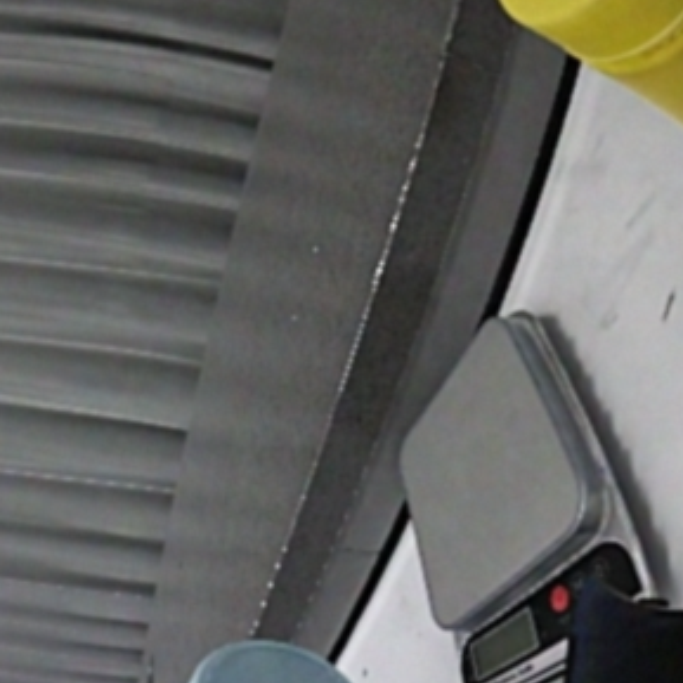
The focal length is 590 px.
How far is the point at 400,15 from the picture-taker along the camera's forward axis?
0.384 metres

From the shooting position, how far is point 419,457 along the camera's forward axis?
38.4cm

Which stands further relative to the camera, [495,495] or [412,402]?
[412,402]

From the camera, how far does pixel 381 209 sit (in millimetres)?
367

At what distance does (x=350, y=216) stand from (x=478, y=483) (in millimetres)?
205

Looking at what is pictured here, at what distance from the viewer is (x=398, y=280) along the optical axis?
1.184ft

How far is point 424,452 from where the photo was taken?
0.380 meters

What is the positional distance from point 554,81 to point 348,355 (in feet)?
0.751

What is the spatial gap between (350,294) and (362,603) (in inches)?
11.86

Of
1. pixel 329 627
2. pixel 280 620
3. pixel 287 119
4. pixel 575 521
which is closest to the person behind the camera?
pixel 575 521

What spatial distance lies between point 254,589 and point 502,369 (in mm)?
299

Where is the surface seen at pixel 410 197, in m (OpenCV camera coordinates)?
(0.041, -0.084, 0.342)

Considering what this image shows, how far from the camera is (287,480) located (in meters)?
0.448

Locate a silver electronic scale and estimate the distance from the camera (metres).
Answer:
(537, 530), 0.264 metres

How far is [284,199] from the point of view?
2.055 feet

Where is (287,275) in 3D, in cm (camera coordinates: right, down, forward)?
(-5.0, -6.3, 56.1)

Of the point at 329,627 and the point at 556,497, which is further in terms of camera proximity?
the point at 329,627

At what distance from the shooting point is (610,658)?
0.226 feet
